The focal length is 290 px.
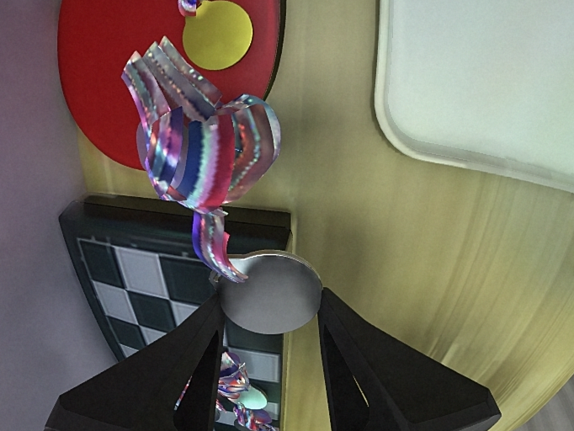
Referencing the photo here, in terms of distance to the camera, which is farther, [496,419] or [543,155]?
[543,155]

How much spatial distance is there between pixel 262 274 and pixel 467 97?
144mm

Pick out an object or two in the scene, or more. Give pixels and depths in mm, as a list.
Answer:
- gold medal (209,39): 128 mm
- silver medal (277,297): 104 mm

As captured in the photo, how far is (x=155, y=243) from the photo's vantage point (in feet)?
0.52

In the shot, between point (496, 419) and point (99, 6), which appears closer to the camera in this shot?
point (496, 419)

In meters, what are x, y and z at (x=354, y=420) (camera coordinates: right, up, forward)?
(0.022, -0.066, 0.076)

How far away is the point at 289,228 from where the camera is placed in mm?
163

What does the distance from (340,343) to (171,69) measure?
3.40 inches

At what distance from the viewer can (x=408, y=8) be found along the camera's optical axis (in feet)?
0.39

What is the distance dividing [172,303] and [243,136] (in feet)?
0.50

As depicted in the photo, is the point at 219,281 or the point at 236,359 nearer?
the point at 219,281

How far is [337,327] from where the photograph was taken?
0.08 meters

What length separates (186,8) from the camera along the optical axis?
4.68 inches

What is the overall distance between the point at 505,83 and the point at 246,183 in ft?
0.54

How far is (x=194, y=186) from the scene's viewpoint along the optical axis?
0.06 metres

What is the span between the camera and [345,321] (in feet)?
0.25

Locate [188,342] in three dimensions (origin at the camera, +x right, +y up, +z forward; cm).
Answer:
(-2.5, -3.3, 6.7)

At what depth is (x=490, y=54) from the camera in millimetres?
119
